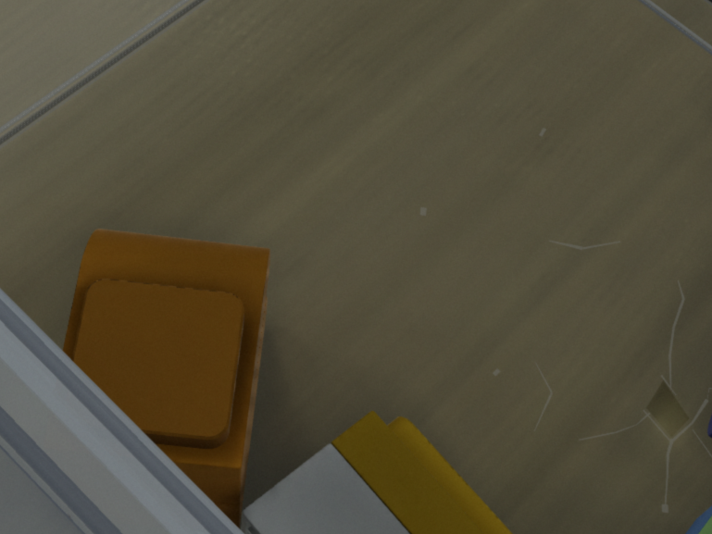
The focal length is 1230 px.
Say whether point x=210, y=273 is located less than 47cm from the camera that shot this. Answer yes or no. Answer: Yes
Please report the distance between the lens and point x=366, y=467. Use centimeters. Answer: 20.5cm
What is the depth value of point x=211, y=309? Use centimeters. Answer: 20.4cm
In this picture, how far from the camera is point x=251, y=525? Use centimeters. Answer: 20.0cm
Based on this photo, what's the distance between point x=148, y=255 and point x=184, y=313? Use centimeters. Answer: 1.7cm
